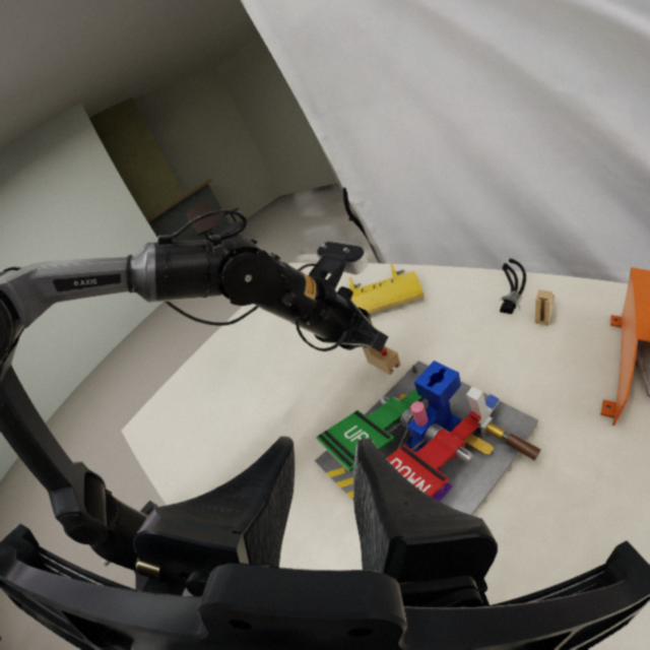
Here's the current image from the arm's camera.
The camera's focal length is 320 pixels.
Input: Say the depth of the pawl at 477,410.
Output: 319 mm.
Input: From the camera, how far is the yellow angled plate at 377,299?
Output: 638 mm.
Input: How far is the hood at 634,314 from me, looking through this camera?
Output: 269 mm.
